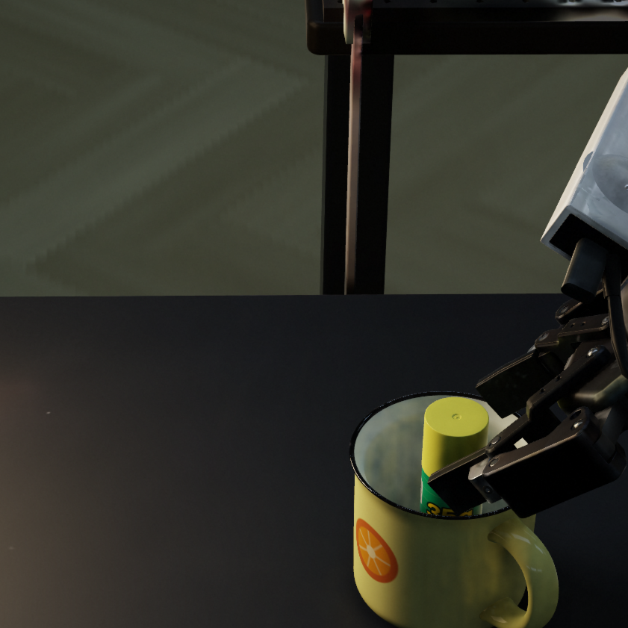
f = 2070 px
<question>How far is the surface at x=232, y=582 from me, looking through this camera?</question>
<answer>1041mm.</answer>
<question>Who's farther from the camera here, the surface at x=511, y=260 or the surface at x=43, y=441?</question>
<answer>The surface at x=511, y=260.</answer>
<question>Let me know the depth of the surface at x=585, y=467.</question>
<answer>849mm.</answer>
